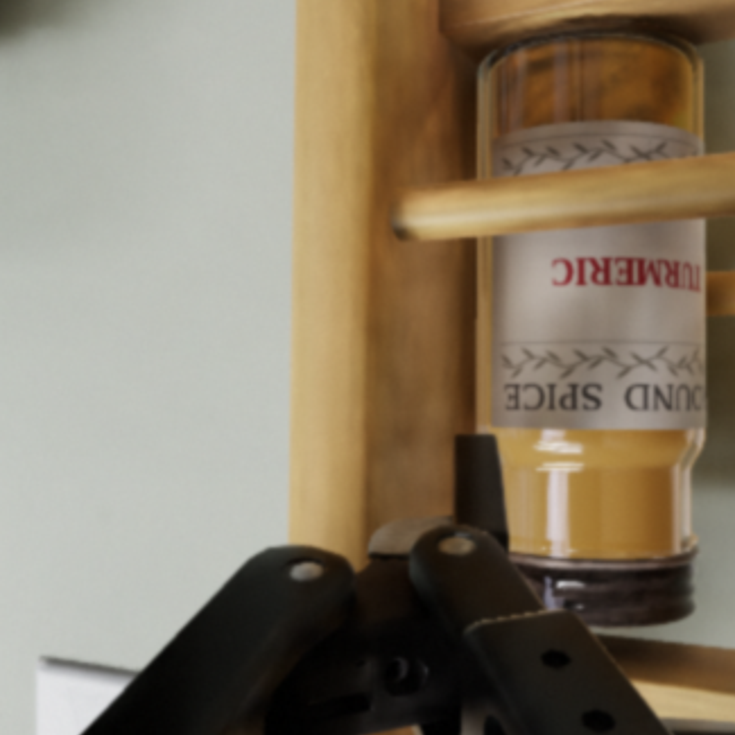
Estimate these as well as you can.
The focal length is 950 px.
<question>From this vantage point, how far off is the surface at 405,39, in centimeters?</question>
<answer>17.3 cm.</answer>
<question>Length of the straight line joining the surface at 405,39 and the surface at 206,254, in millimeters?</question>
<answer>138 mm.</answer>
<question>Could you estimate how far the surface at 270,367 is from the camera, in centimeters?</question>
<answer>28.3 cm.</answer>
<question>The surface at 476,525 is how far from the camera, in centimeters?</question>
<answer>12.9 cm.</answer>
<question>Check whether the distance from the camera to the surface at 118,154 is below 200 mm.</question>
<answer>No.</answer>
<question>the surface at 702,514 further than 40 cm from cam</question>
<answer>No.</answer>
